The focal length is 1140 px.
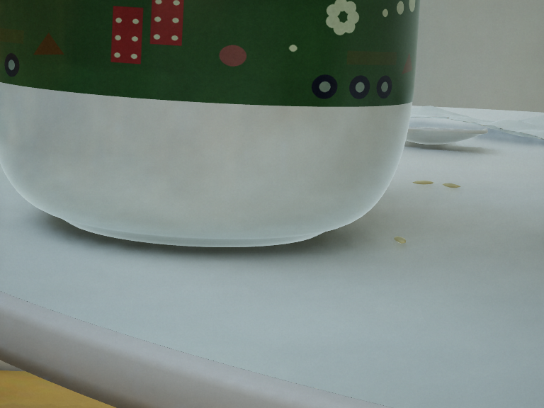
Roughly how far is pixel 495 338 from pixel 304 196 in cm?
7.2

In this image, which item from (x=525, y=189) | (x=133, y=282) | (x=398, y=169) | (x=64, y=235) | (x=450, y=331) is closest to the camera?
(x=450, y=331)

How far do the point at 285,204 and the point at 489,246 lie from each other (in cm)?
7.3

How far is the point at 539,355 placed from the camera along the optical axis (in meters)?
0.216

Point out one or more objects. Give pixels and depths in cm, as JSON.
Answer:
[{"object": "white spoon", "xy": [430, 138], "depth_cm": 56.7}]

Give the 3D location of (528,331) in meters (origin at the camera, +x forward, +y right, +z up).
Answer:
(0.233, 0.052, -0.026)

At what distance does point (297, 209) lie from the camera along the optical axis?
0.926ft

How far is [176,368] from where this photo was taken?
0.201 metres

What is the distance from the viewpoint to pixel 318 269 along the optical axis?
0.278 metres

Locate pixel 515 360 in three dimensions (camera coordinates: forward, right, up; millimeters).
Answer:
(212, 45, -29)

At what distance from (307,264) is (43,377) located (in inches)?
3.17

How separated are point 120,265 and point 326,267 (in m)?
0.051

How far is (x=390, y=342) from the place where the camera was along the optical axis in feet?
0.717

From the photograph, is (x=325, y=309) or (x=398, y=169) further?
(x=398, y=169)

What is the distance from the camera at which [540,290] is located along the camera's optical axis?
270 millimetres

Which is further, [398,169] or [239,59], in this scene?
[398,169]

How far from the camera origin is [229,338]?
214 millimetres

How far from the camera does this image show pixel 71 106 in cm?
27.2
